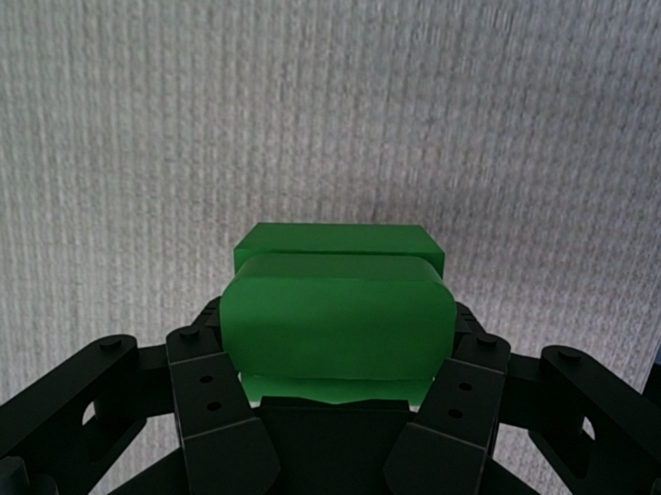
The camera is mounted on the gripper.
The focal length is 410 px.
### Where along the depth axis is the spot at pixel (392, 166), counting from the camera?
I'd say 8.9 inches.

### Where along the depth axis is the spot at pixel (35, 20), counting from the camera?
I'd say 8.2 inches.

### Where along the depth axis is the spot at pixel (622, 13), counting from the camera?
I'd say 8.0 inches.

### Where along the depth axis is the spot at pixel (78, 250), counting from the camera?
I'd say 9.6 inches.

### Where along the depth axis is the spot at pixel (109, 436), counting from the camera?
I'd say 3.9 inches.

